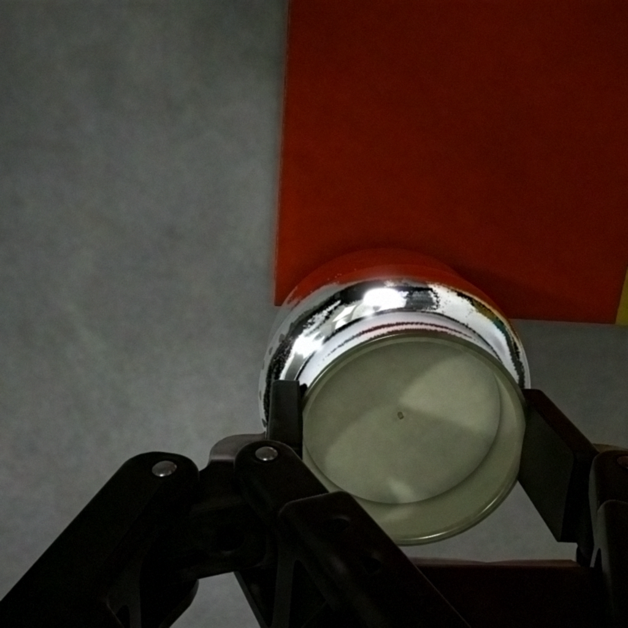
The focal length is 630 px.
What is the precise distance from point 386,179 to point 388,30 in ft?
0.155

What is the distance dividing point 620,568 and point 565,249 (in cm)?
16.0

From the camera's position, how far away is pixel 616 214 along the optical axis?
223mm

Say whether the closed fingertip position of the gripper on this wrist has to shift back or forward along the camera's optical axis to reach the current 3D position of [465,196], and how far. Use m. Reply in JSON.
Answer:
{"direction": "forward", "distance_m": 0.048}

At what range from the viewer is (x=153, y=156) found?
0.253 metres

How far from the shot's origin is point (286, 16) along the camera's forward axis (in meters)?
0.240

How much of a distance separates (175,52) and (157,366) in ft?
0.430

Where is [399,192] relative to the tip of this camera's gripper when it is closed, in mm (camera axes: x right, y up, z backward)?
(6, 69, -47)

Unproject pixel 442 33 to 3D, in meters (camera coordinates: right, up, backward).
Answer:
(0.042, 0.091, -0.204)

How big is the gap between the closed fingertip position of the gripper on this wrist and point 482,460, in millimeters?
29

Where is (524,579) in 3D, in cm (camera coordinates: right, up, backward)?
(3.1, -3.9, -9.2)

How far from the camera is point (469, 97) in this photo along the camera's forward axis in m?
0.210

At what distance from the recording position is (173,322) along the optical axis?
273mm

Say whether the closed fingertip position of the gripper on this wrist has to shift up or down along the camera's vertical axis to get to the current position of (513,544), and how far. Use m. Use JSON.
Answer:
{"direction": "down", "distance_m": 0.089}

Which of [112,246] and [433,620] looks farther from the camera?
[112,246]

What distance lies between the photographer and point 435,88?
8.21 inches

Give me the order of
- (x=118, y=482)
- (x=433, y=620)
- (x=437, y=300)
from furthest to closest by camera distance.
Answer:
1. (x=437, y=300)
2. (x=118, y=482)
3. (x=433, y=620)

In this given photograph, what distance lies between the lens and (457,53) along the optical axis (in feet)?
0.675

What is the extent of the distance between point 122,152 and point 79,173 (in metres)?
0.020

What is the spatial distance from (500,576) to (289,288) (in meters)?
0.148

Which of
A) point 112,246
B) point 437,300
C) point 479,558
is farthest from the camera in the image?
point 479,558

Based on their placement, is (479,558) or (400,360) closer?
(400,360)

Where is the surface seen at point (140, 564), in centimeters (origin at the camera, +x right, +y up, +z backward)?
(-2.7, -3.8, -9.6)

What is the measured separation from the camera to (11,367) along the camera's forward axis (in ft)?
0.909

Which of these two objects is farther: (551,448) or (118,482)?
(551,448)

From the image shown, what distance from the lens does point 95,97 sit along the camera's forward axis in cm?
24.6
